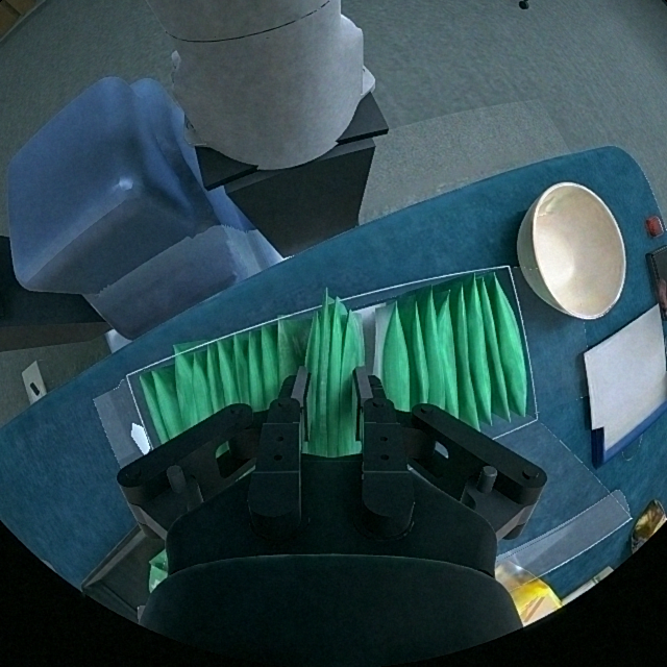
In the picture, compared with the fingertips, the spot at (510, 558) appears lower.
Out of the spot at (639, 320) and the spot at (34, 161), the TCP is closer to the spot at (639, 320).
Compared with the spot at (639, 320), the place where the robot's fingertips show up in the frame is lower.
